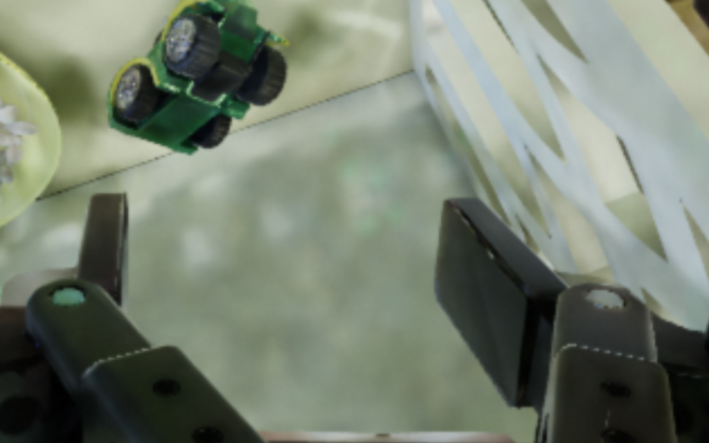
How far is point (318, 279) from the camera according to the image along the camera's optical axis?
1.457 ft

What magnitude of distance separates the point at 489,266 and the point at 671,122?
95mm

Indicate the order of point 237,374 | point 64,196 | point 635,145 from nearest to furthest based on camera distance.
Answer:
1. point 635,145
2. point 237,374
3. point 64,196

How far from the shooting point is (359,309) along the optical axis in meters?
0.44

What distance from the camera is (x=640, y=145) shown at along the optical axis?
24.7 cm

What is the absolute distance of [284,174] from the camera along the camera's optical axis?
1.546 ft

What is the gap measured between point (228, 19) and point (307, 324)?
15.7 cm

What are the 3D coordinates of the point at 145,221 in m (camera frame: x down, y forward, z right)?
(0.001, 0.465, -0.115)

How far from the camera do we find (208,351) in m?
0.43

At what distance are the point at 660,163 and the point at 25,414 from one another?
17.9 cm

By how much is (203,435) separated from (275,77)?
308 millimetres

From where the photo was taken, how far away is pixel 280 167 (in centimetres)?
47.3

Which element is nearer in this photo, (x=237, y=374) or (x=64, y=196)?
(x=237, y=374)

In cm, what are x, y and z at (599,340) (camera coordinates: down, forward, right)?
(1.5, 12.2, 3.0)

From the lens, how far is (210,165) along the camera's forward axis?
47.7cm

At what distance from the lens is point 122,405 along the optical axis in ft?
0.29

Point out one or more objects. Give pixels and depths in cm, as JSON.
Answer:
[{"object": "green toy vehicle", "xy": [181, 84], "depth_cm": 36.6}]
